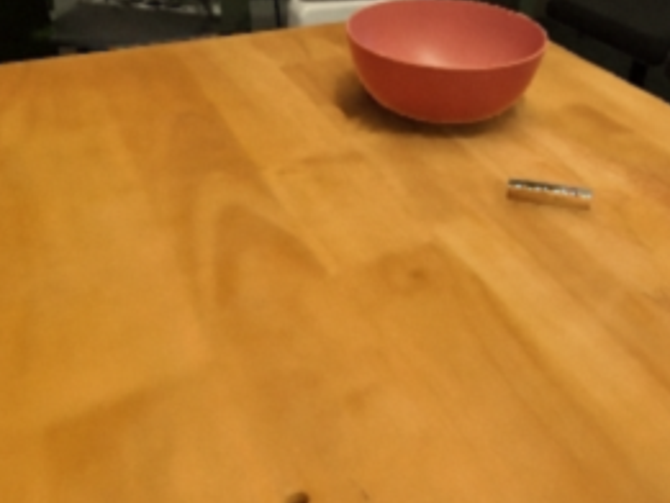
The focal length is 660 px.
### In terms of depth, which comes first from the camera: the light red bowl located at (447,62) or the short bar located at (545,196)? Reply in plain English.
The short bar is closer.

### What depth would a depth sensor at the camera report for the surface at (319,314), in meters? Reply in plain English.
The camera is 0.367 m from the surface at (319,314).

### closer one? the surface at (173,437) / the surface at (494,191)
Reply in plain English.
That's the surface at (173,437).

